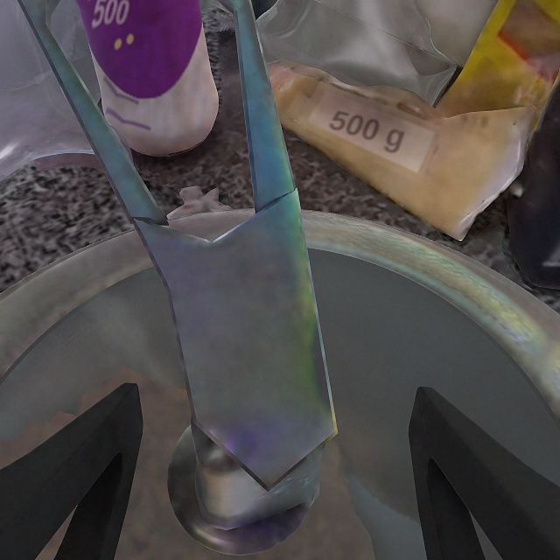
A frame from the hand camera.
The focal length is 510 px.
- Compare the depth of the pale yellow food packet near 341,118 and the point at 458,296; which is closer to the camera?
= point at 458,296
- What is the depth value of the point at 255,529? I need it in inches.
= 4.2
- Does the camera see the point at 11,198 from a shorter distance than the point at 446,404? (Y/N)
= N
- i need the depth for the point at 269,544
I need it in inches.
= 4.2
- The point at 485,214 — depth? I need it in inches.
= 16.3
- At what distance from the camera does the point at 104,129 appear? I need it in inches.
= 3.8
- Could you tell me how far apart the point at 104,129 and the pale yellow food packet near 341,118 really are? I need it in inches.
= 15.0
